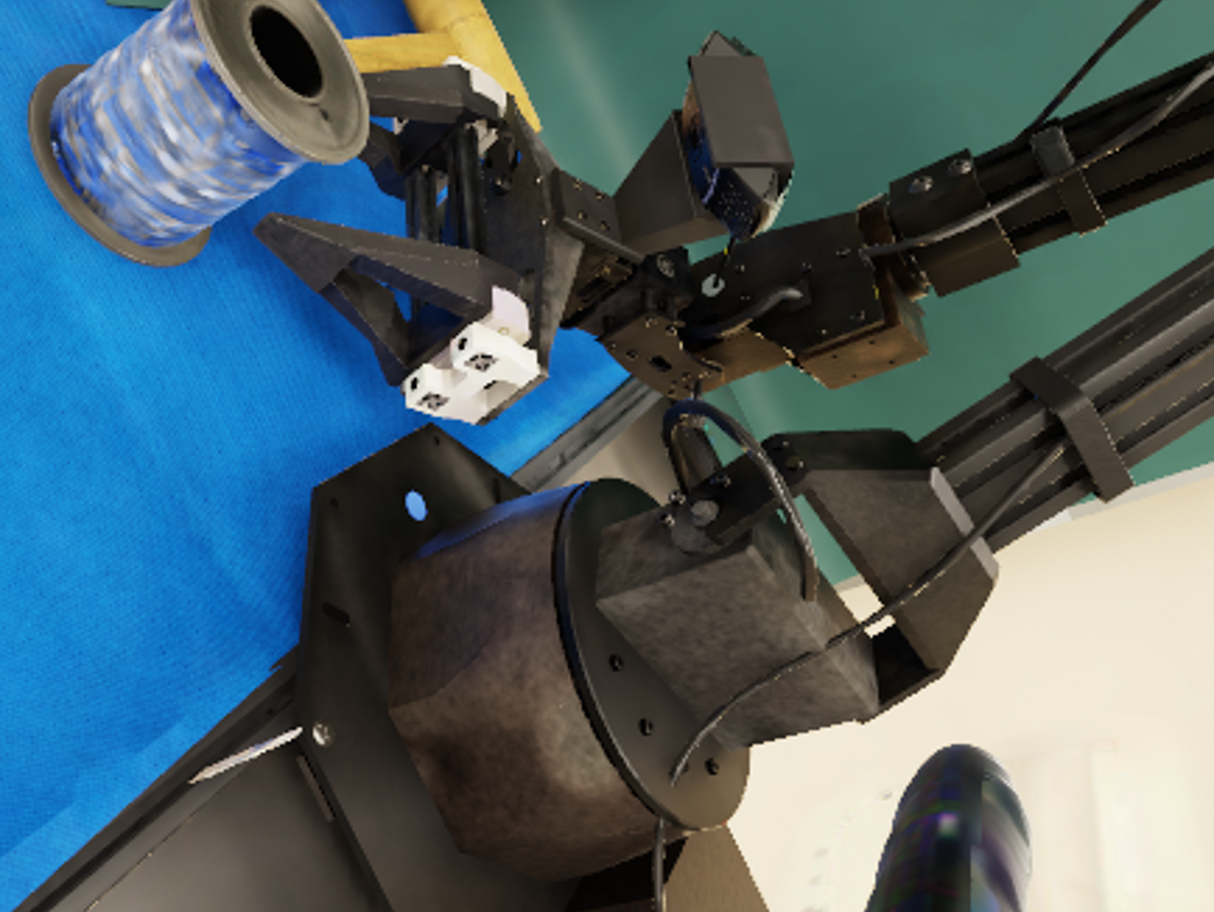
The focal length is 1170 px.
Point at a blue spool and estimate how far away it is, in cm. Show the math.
Pixel: (225, 124)
Opposite edges: (56, 201), (329, 18)
Span in the image = √((329 − 56)² + (201 − 18)²) = 329 px
True span ≈ 11.4 cm
Depth = focal length × true span ÷ span in the image = 1170 × 11.4 ÷ 329 = 40.5 cm
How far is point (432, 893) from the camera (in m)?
0.367
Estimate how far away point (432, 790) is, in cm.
38.4
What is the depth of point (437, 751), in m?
0.379
